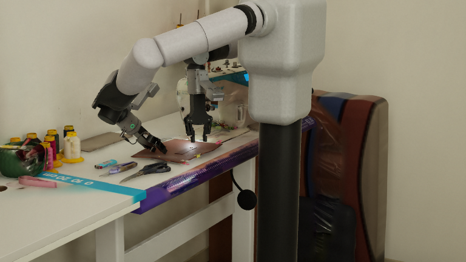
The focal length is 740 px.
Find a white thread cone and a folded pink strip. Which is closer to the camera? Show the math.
White thread cone: at (71, 148), depth ~ 225.3 cm
Folded pink strip: at (32, 182), depth ~ 195.7 cm
Comparison: 195.7 < 225.3
Answer: folded pink strip
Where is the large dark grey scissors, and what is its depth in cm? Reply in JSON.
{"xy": [155, 166], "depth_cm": 221.5}
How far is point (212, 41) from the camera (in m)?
1.911
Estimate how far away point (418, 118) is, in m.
3.088
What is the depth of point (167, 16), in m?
2.883
